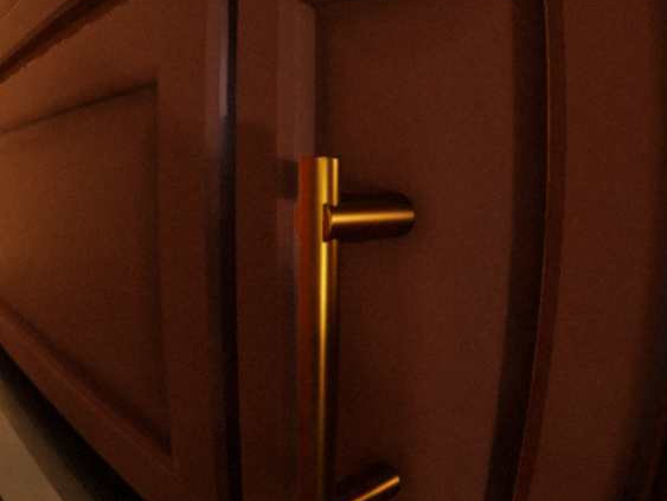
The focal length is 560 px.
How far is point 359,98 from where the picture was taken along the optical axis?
15.6cm

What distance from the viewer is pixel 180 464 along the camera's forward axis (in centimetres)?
25.0

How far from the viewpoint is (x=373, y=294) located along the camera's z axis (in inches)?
6.25

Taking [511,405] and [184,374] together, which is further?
[184,374]

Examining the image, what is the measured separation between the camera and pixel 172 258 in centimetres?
23.2

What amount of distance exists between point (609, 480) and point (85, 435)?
34.5cm

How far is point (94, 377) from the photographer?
0.346 m

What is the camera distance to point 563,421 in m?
0.118

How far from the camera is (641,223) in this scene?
10.3 centimetres

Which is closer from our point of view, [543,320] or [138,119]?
[543,320]

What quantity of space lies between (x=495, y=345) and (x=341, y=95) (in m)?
0.084

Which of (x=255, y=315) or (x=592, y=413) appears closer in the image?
(x=592, y=413)

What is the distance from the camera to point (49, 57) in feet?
1.111

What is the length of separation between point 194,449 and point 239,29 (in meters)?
0.178

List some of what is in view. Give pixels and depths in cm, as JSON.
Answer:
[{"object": "counter drawer", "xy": [476, 190], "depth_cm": 13.6}]

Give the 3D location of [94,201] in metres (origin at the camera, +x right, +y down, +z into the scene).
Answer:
(-0.134, -0.028, 0.295)

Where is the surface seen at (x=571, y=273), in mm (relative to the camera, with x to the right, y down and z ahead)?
(52, 5, 115)

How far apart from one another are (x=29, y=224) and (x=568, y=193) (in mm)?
410
